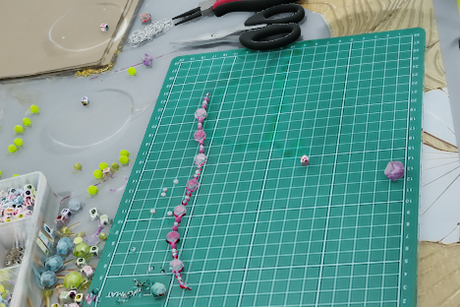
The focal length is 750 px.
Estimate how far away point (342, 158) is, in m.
0.530
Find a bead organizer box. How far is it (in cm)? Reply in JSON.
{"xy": [22, 283], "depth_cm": 48.6}
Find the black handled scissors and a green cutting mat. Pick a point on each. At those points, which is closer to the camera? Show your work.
Black handled scissors: pixel (256, 23), depth: about 65.2 cm
Green cutting mat: pixel (272, 244), depth: about 49.3 cm
Depths: 49.3 < 65.2
Closer to the camera: green cutting mat
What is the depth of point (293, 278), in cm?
47.1
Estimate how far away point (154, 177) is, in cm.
55.9
